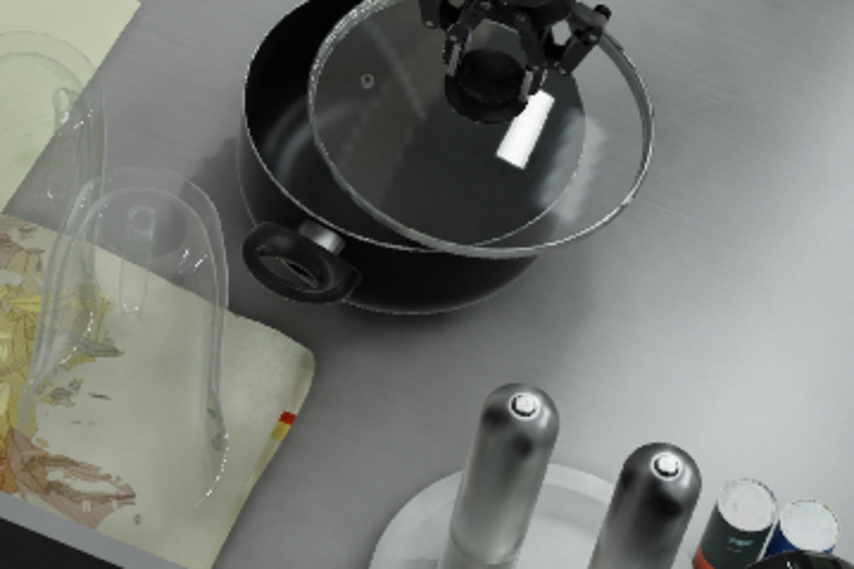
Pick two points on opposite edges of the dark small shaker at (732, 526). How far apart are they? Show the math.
Real span ≈ 3.9 cm
Endpoints: (709, 517), (765, 539)
Span in the image = √((765 − 709)² + (539 − 517)²) = 60 px
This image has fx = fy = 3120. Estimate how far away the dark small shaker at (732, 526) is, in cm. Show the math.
Depth = focal length × real span ÷ span in the image = 3120 × 3.9 ÷ 60 = 202.8 cm
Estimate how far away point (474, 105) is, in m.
2.150
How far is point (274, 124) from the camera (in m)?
2.285
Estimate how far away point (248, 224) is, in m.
2.242
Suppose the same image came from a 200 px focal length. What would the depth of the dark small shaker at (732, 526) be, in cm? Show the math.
Depth = focal length × real span ÷ span in the image = 200 × 3.9 ÷ 60 = 13.0 cm
